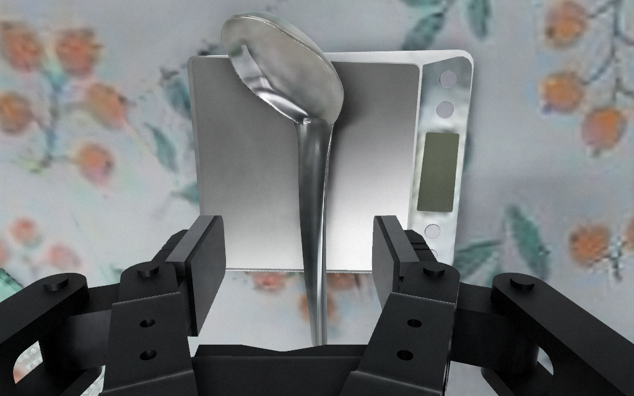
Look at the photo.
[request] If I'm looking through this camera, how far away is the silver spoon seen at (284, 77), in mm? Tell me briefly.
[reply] It's about 175 mm away.
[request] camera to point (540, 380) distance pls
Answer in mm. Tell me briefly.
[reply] I'd estimate 98 mm.
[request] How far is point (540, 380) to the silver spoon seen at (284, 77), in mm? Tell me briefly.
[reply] The distance is about 132 mm.
